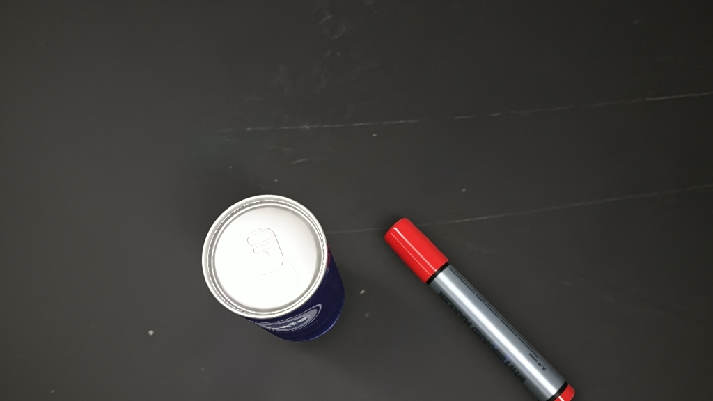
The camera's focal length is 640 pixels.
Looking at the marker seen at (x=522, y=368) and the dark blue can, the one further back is the marker.
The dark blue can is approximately 0.050 m in width.
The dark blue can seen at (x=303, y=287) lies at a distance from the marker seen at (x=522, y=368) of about 0.136 m.
